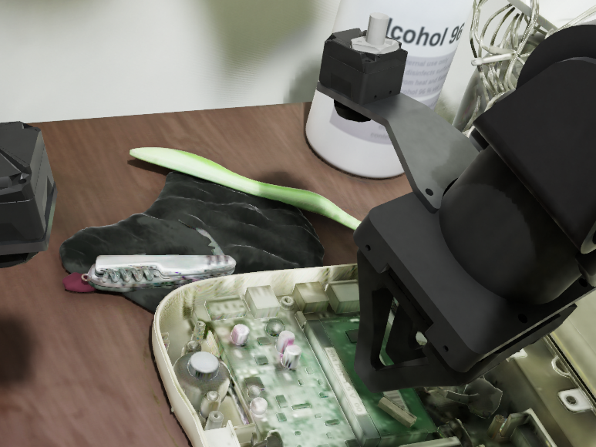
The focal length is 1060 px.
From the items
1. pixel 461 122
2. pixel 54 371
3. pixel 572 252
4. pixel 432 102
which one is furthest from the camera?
pixel 461 122

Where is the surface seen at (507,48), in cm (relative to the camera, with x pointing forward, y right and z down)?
(64.9, 12.8, -10.7)

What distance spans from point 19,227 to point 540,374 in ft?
1.026

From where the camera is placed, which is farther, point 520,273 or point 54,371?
point 54,371

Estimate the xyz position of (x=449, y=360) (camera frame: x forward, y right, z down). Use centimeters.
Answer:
(36.7, 5.2, 4.7)

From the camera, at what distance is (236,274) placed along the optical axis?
1.685 ft

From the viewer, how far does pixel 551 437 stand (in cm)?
48.2

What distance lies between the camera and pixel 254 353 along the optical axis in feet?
1.621

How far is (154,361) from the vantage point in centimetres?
49.0

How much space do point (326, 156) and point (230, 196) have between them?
85 mm

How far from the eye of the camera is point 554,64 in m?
0.320

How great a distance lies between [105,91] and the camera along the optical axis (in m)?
0.729

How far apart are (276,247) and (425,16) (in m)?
0.149

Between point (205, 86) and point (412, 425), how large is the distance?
1.244 feet

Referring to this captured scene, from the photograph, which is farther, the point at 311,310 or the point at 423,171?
the point at 311,310

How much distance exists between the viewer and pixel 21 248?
0.880 feet

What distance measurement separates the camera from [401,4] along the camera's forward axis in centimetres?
57.0

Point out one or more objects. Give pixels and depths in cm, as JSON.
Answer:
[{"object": "small beige block", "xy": [396, 410], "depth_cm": 47.3}, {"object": "green toothbrush", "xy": [311, 198], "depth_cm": 59.2}]
